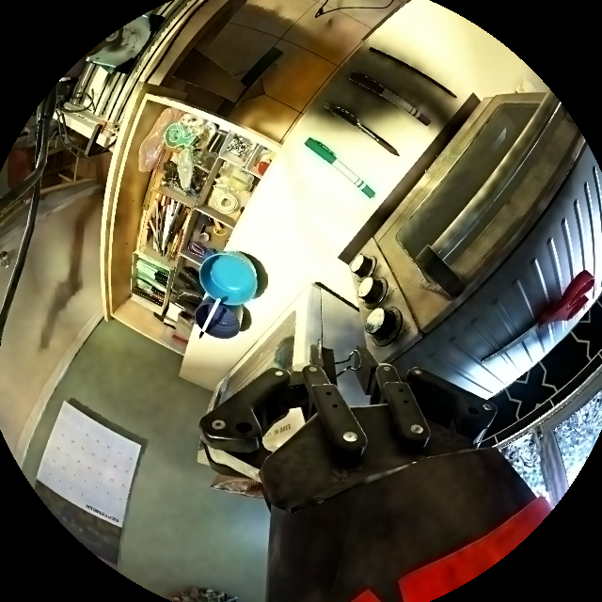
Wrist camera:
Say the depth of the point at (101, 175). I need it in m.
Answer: The estimated depth of the point at (101, 175) from the camera is 1.013 meters.
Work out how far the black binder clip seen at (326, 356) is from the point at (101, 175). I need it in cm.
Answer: Going straight from the black binder clip seen at (326, 356) to the point at (101, 175) covers 198.3 centimeters.
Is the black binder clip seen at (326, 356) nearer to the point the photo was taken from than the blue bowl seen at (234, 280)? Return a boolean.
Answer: True
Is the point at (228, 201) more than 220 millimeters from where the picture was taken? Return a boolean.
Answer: True
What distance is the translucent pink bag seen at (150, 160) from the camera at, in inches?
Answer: Relative to the camera, the translucent pink bag seen at (150, 160) sits at a depth of 15.3 inches.
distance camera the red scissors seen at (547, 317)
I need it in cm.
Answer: The range from the camera to the red scissors seen at (547, 317) is 14.9 centimeters.
